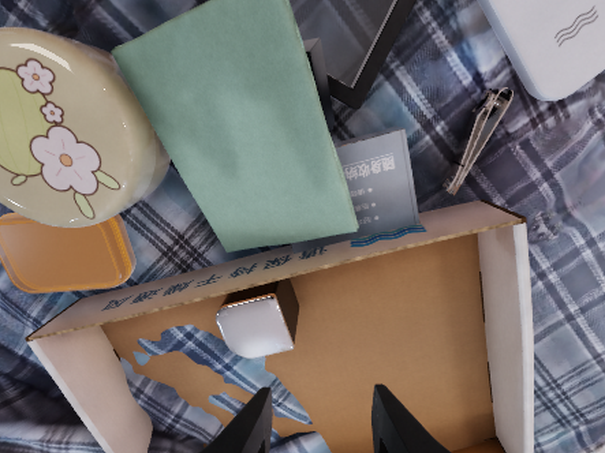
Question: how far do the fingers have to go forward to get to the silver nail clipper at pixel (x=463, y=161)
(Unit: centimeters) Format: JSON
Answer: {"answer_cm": 9.6}

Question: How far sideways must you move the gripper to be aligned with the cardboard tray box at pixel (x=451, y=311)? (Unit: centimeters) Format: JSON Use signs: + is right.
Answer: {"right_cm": 7.8}

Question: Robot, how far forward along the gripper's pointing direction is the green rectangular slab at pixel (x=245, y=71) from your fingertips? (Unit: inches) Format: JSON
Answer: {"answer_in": 2.3}

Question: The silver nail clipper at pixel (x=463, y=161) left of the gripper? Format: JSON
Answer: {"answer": false}

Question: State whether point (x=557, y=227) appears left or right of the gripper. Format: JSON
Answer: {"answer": "right"}

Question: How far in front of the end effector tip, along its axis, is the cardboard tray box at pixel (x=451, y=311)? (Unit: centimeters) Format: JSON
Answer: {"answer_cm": 10.3}

